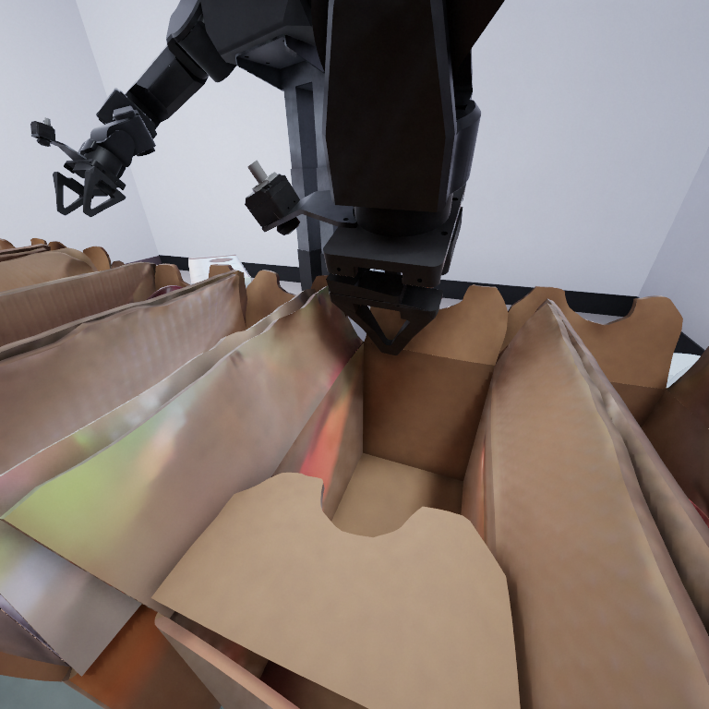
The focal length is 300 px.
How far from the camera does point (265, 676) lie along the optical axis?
18.3 centimetres

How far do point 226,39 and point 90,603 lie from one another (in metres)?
0.841

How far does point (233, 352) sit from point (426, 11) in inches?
5.75

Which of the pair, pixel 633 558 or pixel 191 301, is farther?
pixel 191 301

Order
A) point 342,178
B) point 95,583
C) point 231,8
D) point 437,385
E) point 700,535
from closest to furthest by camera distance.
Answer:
point 700,535 < point 95,583 < point 342,178 < point 437,385 < point 231,8

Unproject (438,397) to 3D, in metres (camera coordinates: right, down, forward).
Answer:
(0.072, 0.037, 0.259)

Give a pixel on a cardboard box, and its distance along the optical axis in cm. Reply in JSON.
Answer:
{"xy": [100, 259], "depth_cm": 39.4}

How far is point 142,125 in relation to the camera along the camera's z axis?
0.669 m

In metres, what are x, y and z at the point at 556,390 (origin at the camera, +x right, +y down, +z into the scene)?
(0.089, 0.016, 0.134)

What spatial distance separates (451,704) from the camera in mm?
73

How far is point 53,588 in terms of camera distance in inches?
3.61

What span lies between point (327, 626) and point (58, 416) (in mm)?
175

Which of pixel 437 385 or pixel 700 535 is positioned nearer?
pixel 700 535

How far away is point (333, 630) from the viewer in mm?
87

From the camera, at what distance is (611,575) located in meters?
0.072

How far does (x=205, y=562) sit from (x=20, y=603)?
4.7cm

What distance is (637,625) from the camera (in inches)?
2.47

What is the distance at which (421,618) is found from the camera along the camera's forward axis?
88 mm
